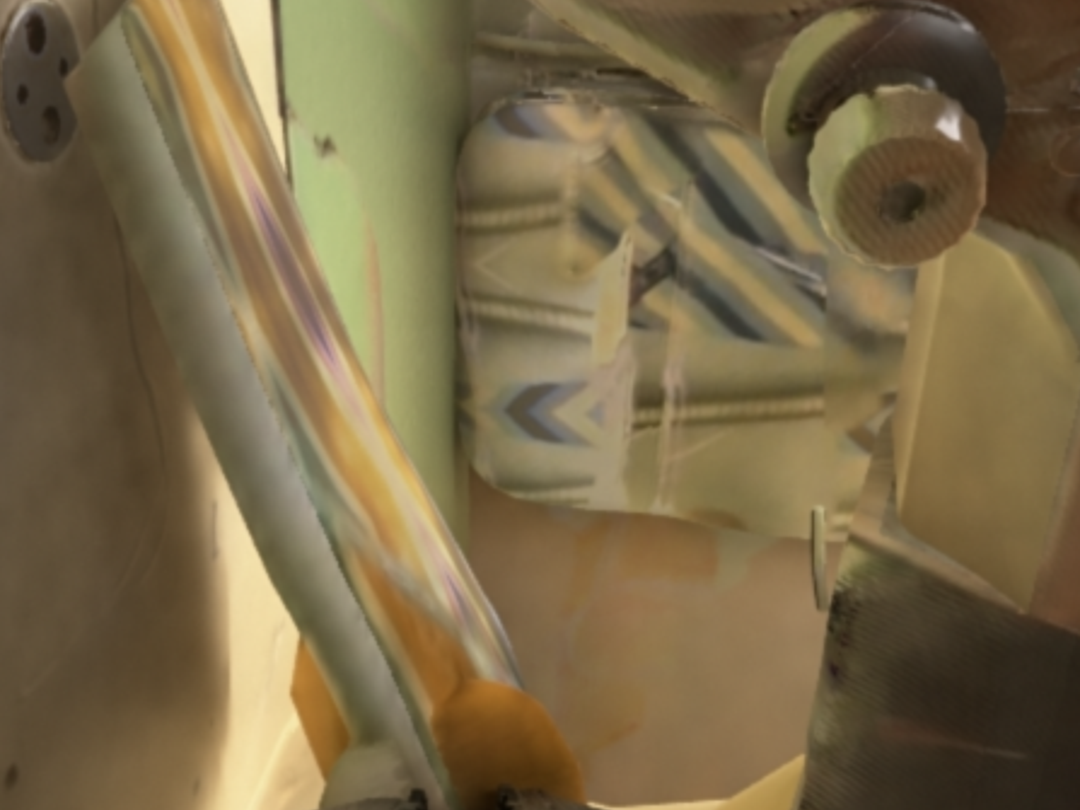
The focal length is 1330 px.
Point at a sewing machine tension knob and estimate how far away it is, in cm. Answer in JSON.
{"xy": [895, 148], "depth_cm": 13.4}
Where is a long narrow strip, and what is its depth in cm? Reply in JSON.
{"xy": [213, 267], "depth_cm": 15.2}
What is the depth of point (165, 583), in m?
0.272
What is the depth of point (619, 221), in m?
0.526
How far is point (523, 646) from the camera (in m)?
0.706
